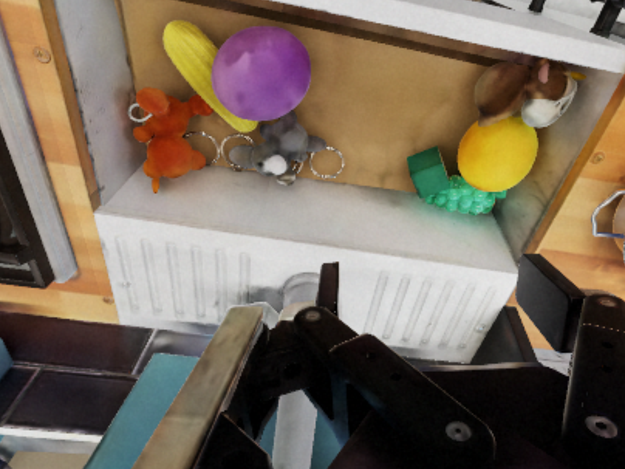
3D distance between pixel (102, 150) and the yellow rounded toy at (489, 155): 28 cm
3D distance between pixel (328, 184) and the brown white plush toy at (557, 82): 20 cm
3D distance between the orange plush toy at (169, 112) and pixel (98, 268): 13 cm
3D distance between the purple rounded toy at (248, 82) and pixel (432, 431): 25 cm
